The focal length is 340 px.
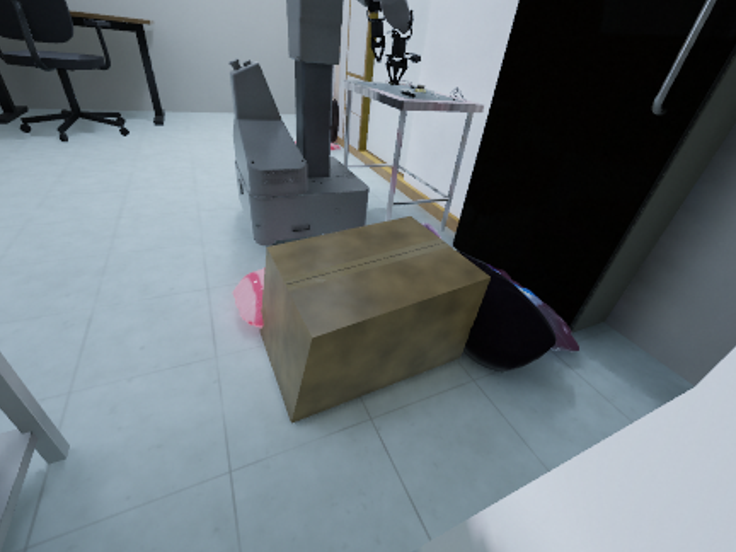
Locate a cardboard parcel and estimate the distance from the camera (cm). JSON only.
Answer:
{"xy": [346, 345], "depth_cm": 72.9}

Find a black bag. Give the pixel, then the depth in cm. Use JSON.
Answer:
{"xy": [501, 345], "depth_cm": 89.0}

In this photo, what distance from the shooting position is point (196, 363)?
0.907 metres

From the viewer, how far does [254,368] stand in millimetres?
911

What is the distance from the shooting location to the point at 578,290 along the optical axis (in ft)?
3.422

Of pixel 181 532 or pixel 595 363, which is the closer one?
pixel 181 532

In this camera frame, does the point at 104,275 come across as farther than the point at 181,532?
Yes

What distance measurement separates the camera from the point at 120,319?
1010 mm

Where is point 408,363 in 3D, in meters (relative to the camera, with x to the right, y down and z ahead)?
(0.106, 0.232, 0.890)

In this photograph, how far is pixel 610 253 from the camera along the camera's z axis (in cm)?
93.8

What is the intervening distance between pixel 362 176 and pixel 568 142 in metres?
1.466

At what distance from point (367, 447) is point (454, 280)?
438 mm

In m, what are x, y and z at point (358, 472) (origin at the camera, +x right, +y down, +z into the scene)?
(-0.020, 0.417, 0.720)

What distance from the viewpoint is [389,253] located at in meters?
0.921

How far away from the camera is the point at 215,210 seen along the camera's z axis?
1.654 metres

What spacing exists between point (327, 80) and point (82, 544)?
4.719 ft

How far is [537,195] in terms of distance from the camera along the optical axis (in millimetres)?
1114

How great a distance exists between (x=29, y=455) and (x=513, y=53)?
5.208 feet

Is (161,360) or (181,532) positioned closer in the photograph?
(181,532)
